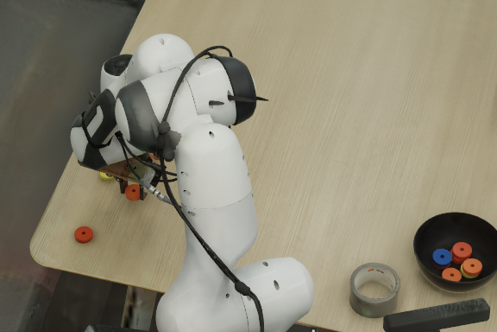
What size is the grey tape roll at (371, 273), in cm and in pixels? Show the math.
Physical span ≈ 10.4 cm
Opposite edges: (374, 262), (374, 317)
Apparent span = 317 - 262 = 55 px
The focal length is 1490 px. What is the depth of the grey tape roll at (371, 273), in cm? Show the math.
Distance from the camera = focal length × physical span / apparent span = 1490 × 10.4 / 55 = 281.7 cm
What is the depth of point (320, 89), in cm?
313.5
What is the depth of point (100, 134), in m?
2.508
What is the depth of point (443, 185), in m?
2.962
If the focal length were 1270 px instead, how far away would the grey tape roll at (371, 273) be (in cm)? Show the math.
Distance from the camera = focal length × physical span / apparent span = 1270 × 10.4 / 55 = 240.1 cm
